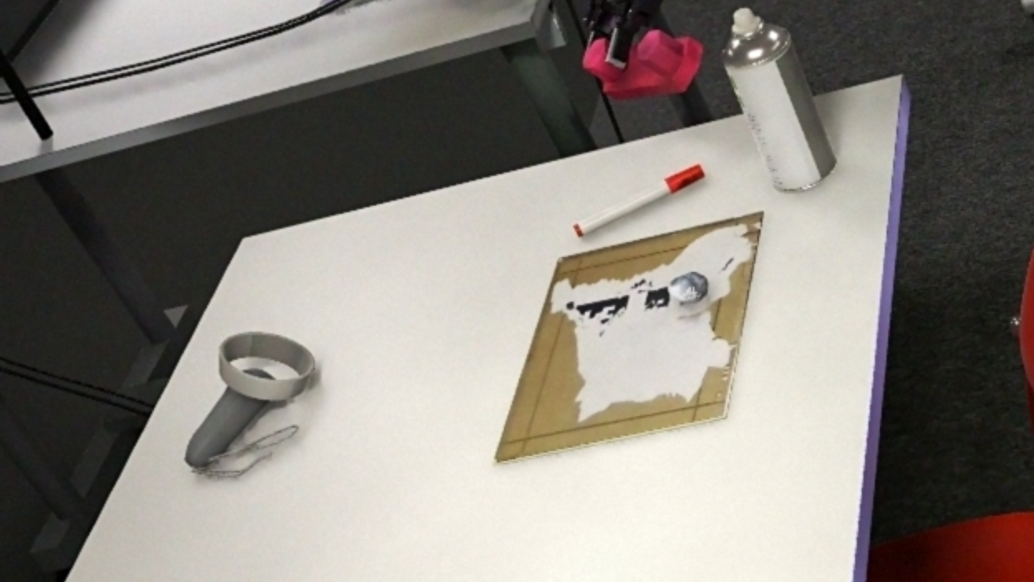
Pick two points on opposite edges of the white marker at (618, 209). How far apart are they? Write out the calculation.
True size ~ 9.8 cm
Endpoints: (575, 231), (667, 187)
Apparent size = sqrt((667 - 575)**2 + (231 - 187)**2) = 102 px
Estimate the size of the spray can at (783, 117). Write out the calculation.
True size ~ 18.5 cm
Endpoints: (739, 8), (813, 188)
Apparent size = sqrt((813 - 739)**2 + (188 - 8)**2) = 195 px
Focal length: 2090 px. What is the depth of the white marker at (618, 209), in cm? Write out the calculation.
Depth = focal length * true size / apparent size = 2090 * 9.8 / 102 = 200.8 cm
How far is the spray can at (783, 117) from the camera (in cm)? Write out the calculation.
Depth = focal length * true size / apparent size = 2090 * 18.5 / 195 = 198.3 cm
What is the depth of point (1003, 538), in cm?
189.4
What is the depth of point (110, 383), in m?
3.691
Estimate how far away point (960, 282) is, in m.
2.995
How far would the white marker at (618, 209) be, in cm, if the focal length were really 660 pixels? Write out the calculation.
Depth = focal length * true size / apparent size = 660 * 9.8 / 102 = 63.4 cm
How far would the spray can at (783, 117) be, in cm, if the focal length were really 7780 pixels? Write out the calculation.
Depth = focal length * true size / apparent size = 7780 * 18.5 / 195 = 738.1 cm
